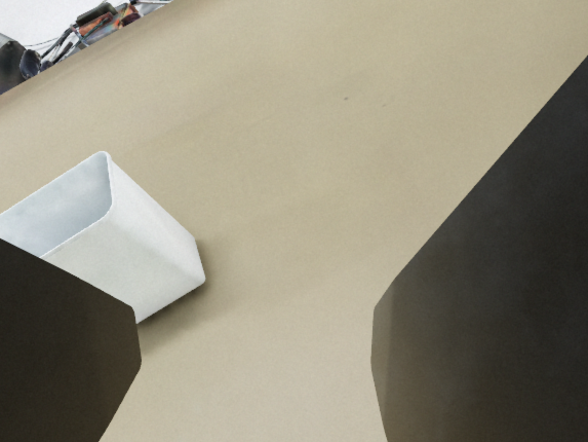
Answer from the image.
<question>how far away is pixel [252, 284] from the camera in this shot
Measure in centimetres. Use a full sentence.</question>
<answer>The z-distance from the camera to pixel [252, 284] is 28.3 centimetres.</answer>
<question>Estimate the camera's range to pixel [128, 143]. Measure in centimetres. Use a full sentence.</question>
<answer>Pixel [128, 143] sits 43.2 centimetres from the camera.</answer>
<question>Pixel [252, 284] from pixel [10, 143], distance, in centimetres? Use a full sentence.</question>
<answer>The distance separating pixel [252, 284] and pixel [10, 143] is roughly 42.6 centimetres.</answer>
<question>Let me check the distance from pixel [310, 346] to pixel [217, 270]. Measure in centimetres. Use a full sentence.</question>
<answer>In the real scene, pixel [310, 346] and pixel [217, 270] are separated by 9.2 centimetres, point to point.</answer>
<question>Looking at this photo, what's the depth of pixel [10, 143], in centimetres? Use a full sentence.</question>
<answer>The depth of pixel [10, 143] is 53.8 centimetres.</answer>
